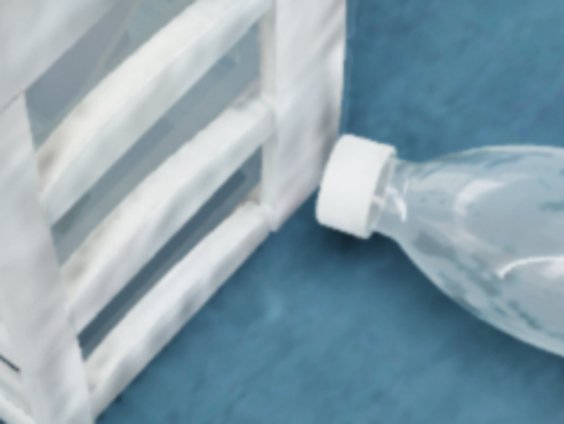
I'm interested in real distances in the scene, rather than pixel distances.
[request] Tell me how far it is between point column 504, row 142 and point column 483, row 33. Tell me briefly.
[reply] About 4.8 centimetres, straight-line.
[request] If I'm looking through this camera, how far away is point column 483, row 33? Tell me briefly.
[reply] I'd say 65.5 centimetres.
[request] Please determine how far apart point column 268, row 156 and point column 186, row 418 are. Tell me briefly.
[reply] About 9.0 centimetres apart.
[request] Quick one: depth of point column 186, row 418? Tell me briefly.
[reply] The depth is 58.0 centimetres.
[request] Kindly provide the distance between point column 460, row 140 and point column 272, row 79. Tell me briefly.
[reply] About 11.1 centimetres.
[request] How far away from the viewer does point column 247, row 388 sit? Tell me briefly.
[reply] The depth is 58.5 centimetres.
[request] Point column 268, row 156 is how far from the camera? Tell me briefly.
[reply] It's roughly 58.0 centimetres from the lens.
